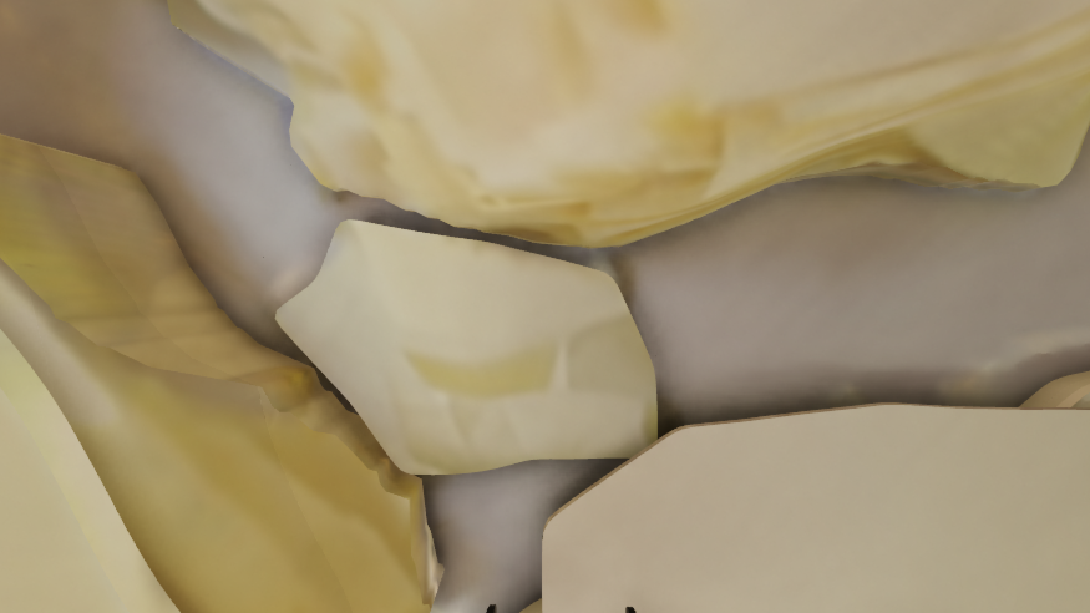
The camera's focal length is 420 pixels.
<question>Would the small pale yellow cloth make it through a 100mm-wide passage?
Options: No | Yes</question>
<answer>Yes</answer>
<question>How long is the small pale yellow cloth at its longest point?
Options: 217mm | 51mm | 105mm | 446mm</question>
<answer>105mm</answer>
